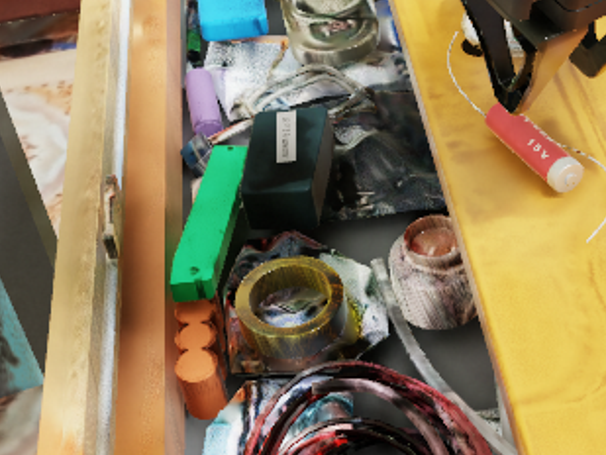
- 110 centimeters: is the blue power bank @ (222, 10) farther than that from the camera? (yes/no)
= no
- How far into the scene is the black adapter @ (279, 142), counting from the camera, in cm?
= 68.8
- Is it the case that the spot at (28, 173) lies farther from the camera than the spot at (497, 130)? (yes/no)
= yes
